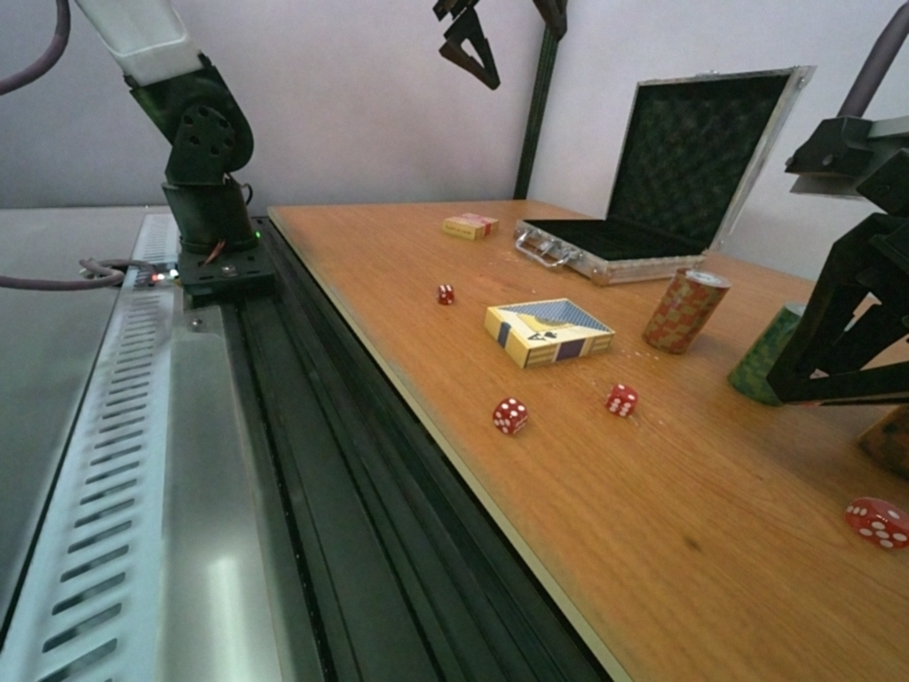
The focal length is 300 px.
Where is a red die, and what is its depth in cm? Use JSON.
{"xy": [883, 526], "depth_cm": 14.4}
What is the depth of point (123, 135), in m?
0.444
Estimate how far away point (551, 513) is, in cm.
14.6
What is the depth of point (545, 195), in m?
0.878
